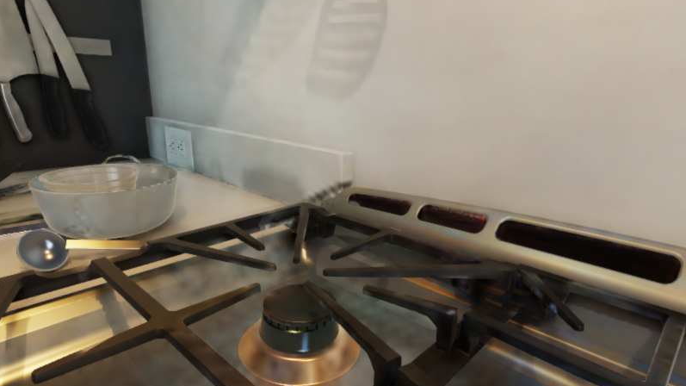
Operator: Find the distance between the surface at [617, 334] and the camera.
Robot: Somewhere near 31.8 centimetres.
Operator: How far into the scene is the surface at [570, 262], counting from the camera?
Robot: I'd estimate 34.6 centimetres.
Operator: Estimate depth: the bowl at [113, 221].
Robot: That's 47.7 centimetres.
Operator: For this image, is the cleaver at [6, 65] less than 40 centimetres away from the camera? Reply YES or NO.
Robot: NO
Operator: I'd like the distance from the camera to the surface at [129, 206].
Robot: 48.0 centimetres from the camera.
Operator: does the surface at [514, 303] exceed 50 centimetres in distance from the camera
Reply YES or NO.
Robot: NO
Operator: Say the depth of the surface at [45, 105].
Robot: I'd say 85.5 centimetres.
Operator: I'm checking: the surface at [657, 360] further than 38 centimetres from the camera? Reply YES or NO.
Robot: NO
